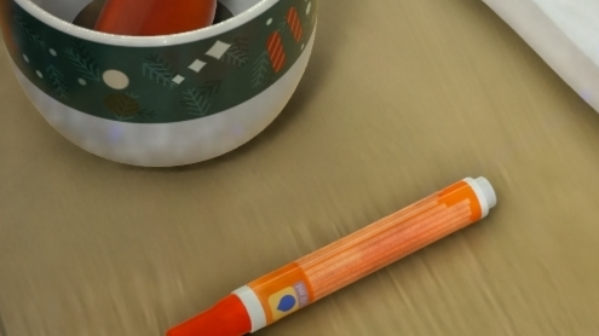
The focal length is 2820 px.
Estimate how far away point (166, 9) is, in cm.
103.5
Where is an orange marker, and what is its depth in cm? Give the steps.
Location: (343, 261)
Opposite edges: (246, 309), (492, 187)
Size in pixels = √((492 - 246)² + (309 - 187)²) = 275 px
Physical size ≈ 10.4 cm
Depth = focal length · physical size / size in pixels = 2820 · 10.4 / 275 = 106.6 cm
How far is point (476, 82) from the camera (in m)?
1.081
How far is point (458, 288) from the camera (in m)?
1.015
